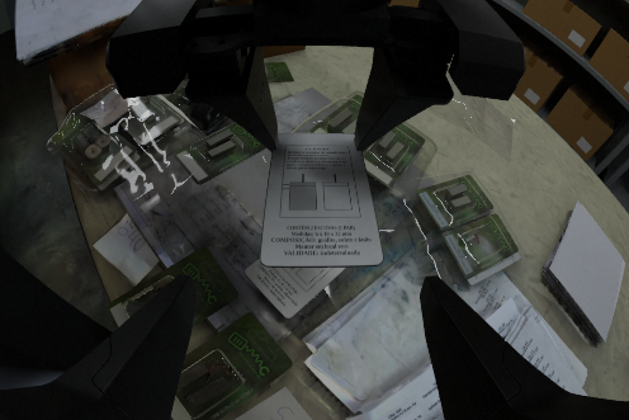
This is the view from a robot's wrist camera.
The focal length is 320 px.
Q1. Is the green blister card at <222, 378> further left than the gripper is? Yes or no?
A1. Yes

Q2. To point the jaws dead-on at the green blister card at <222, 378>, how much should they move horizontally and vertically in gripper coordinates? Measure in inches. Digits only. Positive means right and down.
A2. (-2.5, 5.3)

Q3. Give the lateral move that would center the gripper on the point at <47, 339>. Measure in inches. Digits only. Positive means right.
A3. -12.8

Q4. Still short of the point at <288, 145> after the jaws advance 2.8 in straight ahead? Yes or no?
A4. Yes

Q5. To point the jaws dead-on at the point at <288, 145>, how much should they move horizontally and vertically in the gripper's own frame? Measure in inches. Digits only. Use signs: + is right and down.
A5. (-0.6, -0.1)

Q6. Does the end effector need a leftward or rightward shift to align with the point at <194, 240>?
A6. left

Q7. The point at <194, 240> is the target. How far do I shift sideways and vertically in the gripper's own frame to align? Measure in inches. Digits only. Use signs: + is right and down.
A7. (-4.2, 3.7)

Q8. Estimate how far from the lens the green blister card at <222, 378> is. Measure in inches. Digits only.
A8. 7.7

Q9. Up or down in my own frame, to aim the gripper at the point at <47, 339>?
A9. down

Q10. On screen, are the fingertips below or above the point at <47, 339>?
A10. Above

